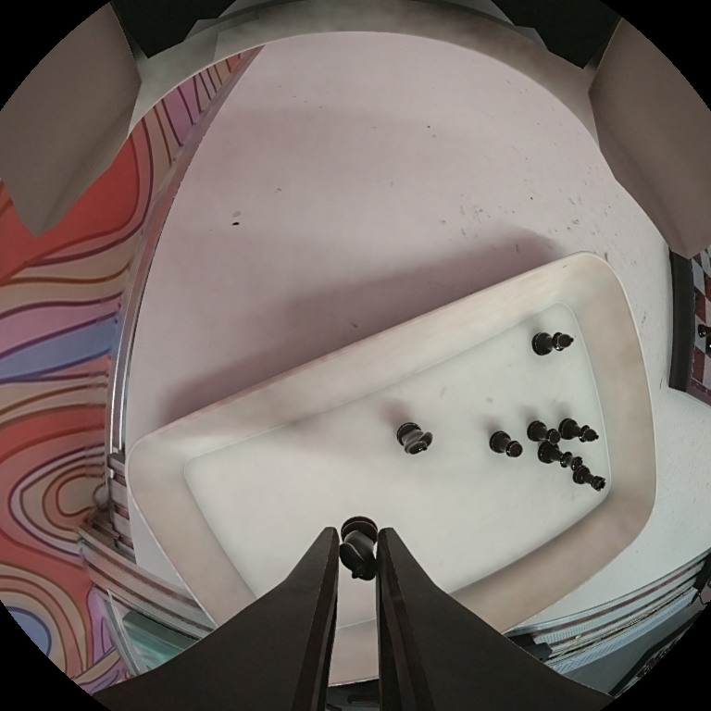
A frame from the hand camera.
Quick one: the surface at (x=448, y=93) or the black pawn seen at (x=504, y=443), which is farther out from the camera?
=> Looks like the surface at (x=448, y=93).
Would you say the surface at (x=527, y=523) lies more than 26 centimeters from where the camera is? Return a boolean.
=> False
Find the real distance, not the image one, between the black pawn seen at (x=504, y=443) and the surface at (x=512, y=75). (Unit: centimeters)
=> Around 31.2 centimeters.
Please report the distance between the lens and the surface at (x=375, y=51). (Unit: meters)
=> About 0.159 meters from the camera.
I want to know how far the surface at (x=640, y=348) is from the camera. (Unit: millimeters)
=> It's roughly 107 millimeters from the lens.
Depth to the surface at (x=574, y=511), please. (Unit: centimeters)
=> About 14.1 centimeters.
